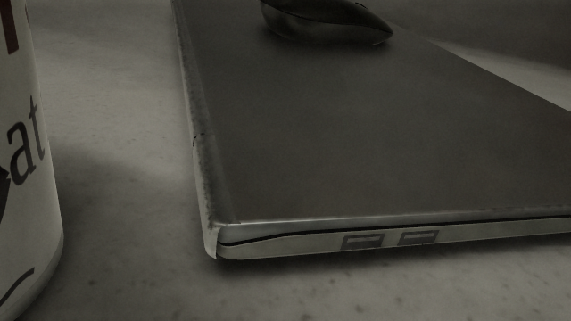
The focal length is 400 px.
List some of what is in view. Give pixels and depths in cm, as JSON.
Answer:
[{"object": "grey rectangular slab", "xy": [388, 123], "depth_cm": 18.2}]

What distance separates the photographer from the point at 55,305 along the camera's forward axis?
102mm

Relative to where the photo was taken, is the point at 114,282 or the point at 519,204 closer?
the point at 114,282

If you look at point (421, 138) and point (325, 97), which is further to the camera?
point (325, 97)

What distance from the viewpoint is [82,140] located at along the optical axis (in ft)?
0.562

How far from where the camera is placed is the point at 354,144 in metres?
0.158

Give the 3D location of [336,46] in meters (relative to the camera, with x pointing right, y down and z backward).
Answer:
(0.038, -0.084, -0.295)

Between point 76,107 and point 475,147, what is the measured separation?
7.40 inches

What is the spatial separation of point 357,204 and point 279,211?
0.025 m

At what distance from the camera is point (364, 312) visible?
11.5cm

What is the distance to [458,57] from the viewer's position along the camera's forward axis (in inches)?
13.06

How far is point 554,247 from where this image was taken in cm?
15.6

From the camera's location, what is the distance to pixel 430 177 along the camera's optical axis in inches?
5.65

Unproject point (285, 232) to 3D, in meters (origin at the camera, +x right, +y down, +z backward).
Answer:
(0.000, 0.020, -0.111)

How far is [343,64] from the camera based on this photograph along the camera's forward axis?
0.255m

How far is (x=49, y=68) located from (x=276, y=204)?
19.2 cm

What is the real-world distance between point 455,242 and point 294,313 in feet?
0.239

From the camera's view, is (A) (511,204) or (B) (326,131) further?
(B) (326,131)
